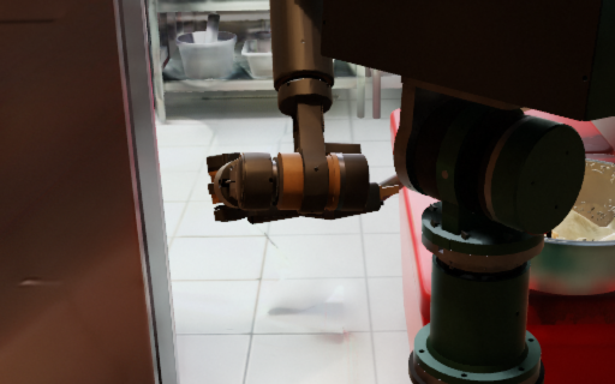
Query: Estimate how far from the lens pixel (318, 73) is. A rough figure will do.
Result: 107 cm
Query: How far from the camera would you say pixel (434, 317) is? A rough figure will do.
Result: 97 cm
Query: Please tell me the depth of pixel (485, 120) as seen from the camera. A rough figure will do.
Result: 88 cm
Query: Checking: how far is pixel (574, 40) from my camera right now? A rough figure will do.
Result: 71 cm
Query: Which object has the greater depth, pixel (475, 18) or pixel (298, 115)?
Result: Pixel (298, 115)
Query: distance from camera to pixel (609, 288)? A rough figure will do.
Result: 135 cm
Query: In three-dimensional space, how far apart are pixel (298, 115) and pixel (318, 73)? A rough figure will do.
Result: 6 cm
